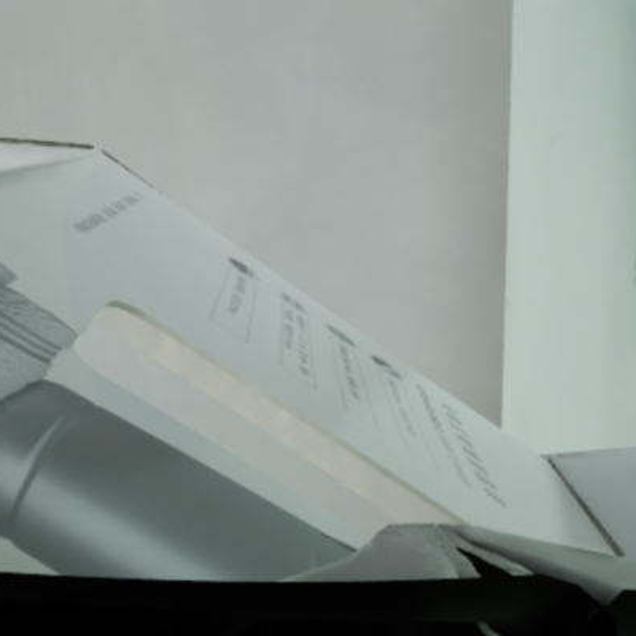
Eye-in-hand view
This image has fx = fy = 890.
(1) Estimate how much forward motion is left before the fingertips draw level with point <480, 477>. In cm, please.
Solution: ~12.2 cm
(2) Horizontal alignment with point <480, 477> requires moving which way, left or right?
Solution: right
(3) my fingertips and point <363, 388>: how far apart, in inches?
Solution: ~6.4 in
